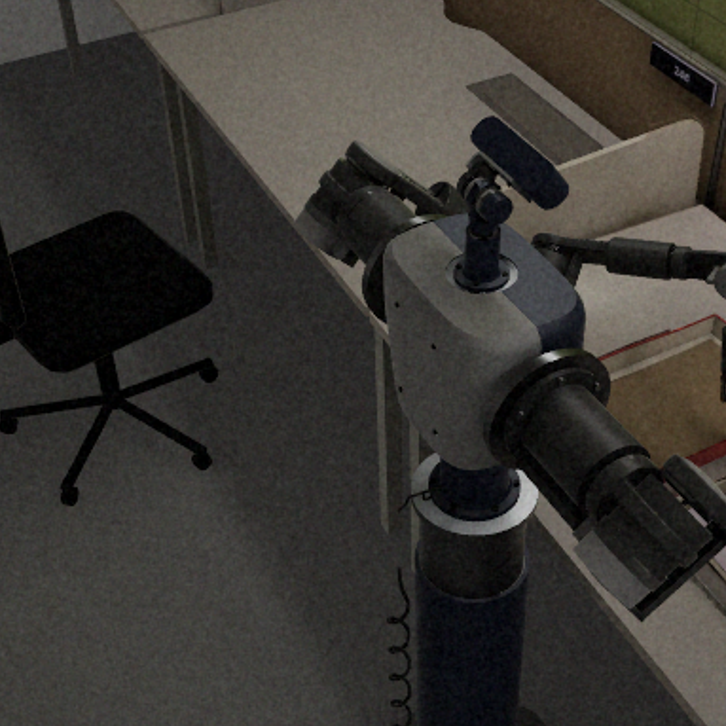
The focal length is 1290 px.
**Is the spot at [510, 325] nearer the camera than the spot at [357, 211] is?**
Yes

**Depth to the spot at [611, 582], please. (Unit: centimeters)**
140 centimetres

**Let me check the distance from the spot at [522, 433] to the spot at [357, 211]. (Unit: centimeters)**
48 centimetres

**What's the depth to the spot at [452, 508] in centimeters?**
184 centimetres

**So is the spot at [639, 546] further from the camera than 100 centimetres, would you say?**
Yes

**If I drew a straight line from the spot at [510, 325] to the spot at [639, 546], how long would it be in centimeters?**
32 centimetres

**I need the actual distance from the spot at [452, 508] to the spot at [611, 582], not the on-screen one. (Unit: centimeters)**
46 centimetres

